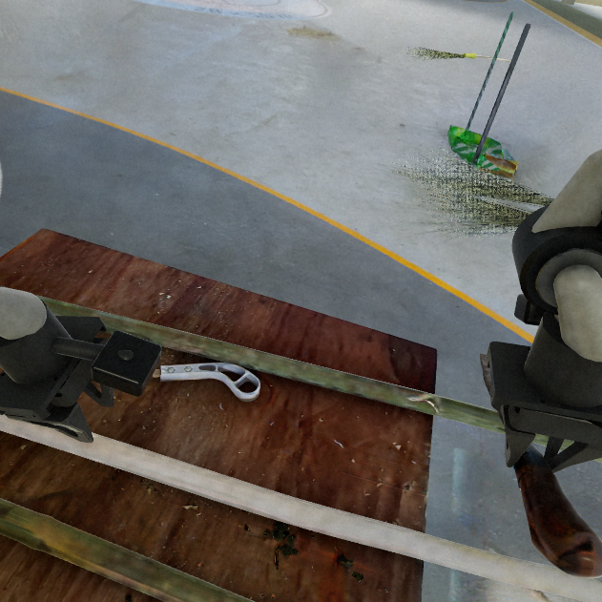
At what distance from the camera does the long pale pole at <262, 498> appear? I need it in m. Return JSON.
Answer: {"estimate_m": 0.480}
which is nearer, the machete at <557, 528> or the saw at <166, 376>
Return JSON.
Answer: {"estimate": "machete"}
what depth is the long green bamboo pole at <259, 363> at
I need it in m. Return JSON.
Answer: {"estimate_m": 0.628}
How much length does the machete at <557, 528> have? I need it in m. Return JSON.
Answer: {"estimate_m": 0.104}
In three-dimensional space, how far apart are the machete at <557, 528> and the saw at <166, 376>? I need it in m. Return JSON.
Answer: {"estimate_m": 0.443}
